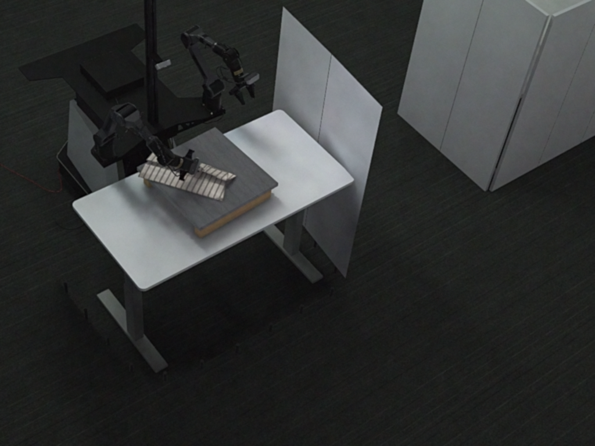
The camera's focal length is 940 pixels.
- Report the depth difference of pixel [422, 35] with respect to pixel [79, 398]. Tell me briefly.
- The depth gap between pixel [79, 398] and the farther pixel [422, 35] is 1.05 meters.
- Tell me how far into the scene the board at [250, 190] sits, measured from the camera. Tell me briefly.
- In camera coordinates, the board at [250, 190] has a depth of 4.28 meters.
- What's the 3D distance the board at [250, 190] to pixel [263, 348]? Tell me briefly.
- The distance separating the board at [250, 190] and pixel [263, 348] is roughly 0.89 meters.
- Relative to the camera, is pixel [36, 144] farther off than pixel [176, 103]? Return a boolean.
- true
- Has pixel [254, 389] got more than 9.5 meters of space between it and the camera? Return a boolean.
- false
